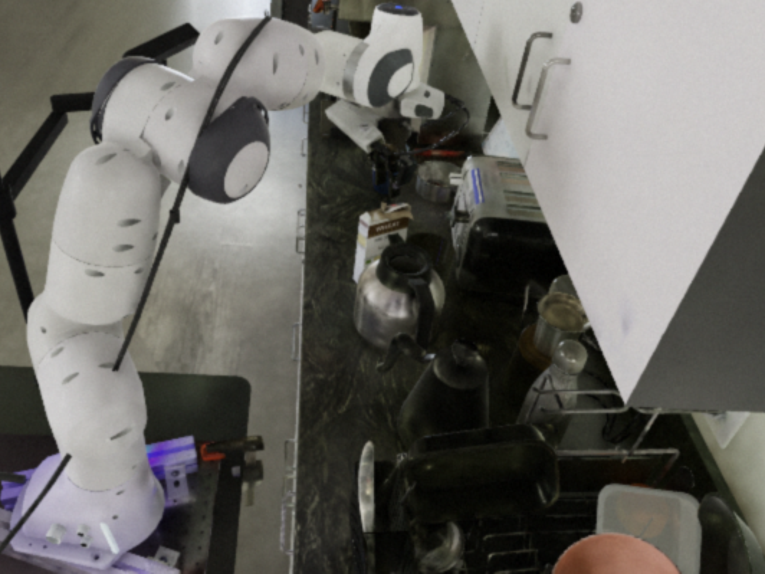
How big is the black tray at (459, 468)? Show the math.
True span ≈ 19.1 cm
Opposite edges: (404, 482), (557, 464)
Span in pixels = √((557 - 404)² + (482 - 464)²) = 154 px
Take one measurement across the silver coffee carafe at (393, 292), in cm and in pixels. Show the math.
True span ≈ 15.7 cm
Opposite edges: (358, 284), (442, 304)
Span in pixels = √((442 - 358)² + (304 - 284)²) = 86 px
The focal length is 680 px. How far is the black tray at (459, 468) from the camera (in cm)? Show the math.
Depth = focal length · true span / span in pixels = 680 · 19.1 / 154 = 84.3 cm
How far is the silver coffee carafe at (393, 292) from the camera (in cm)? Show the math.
Depth = focal length · true span / span in pixels = 680 · 15.7 / 86 = 124.1 cm
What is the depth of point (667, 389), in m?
0.60
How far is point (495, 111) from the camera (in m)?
2.06
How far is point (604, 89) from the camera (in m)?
0.69
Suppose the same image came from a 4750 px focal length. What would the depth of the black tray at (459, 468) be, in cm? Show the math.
Depth = focal length · true span / span in pixels = 4750 · 19.1 / 154 = 589.1 cm
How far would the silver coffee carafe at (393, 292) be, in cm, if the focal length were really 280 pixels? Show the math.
Depth = focal length · true span / span in pixels = 280 · 15.7 / 86 = 51.1 cm
